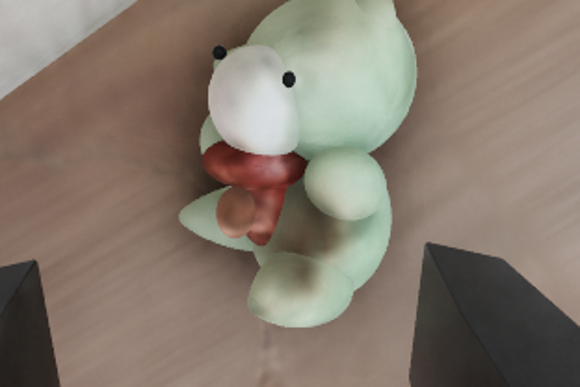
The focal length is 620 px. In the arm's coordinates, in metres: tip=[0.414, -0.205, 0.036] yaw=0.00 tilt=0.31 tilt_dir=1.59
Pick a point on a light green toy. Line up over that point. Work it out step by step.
Light green toy: at (268, 90)
Going straight down, the gripper lands at: (250, 239)
Offset right in the picture ≈ 0.004 m
Offset up in the picture ≈ 0.032 m
Picture right, in the arm's axes = (cos(yaw), sin(yaw)) = (cos(0.00), sin(0.00)) = (1.000, 0.000)
Picture up, in the arm's axes = (-sin(yaw), cos(yaw)) = (0.000, 1.000)
Move = offset right · picture right + offset up · picture up = 0.004 · (1.000, 0.000) + 0.032 · (0.000, 1.000) = (0.004, 0.032) m
New position = tip + move = (0.414, -0.205) + (0.004, 0.032) = (0.418, -0.173) m
Distance to move = √(0.004² + 0.032²) = 0.032 m
Lined up already (within 0.02 m)? 0.032 ≥ 0.02, so no
